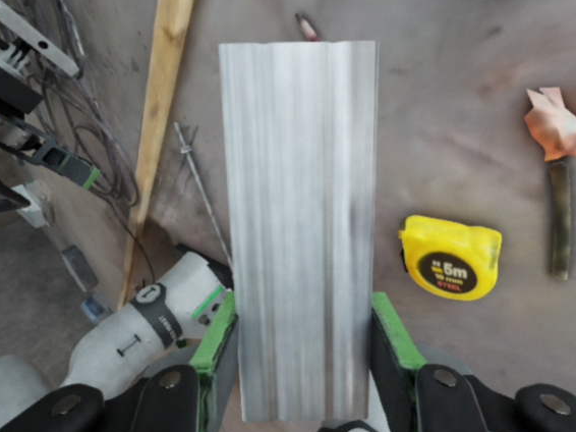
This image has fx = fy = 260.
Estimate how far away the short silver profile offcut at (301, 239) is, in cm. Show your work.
Real span ≈ 12.6 cm
Endpoints: (298, 41), (304, 420)
Span in the image = √((304 − 298)² + (420 − 41)²) = 379 px
Distance from the camera = focal length × real span / span in the image = 260 × 12.6 / 379 = 8.6 cm
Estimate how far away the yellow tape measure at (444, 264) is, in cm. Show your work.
Real span ≈ 6.8 cm
Endpoints: (439, 295), (452, 222)
Span in the image = √((452 − 439)² + (295 − 222)²) = 74 px
Distance from the camera = focal length × real span / span in the image = 260 × 6.8 / 74 = 23.9 cm
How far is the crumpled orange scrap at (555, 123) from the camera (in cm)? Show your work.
Real span ≈ 4.5 cm
Endpoints: (540, 93), (571, 154)
Span in the image = √((571 − 540)² + (154 − 93)²) = 68 px
Distance from the camera = focal length × real span / span in the image = 260 × 4.5 / 68 = 17.2 cm
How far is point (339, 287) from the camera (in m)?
0.087
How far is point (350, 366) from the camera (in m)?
0.092
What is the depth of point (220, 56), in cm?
7.5
